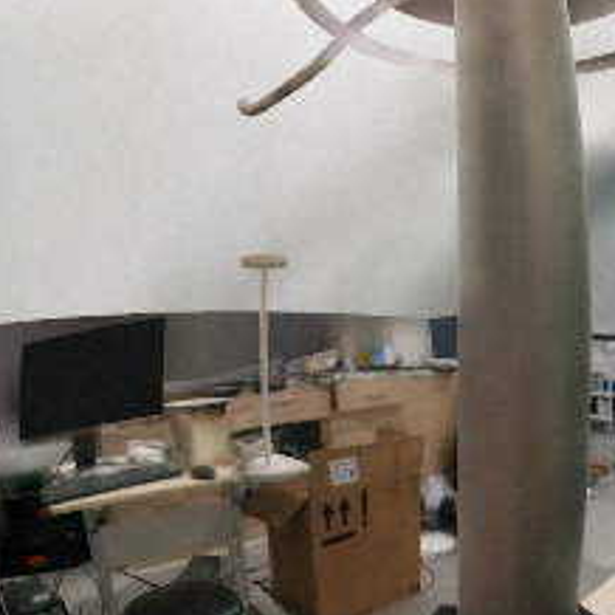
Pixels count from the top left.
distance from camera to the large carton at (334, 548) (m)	1.5
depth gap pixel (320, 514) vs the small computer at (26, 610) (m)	0.4
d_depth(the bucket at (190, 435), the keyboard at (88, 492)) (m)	0.3
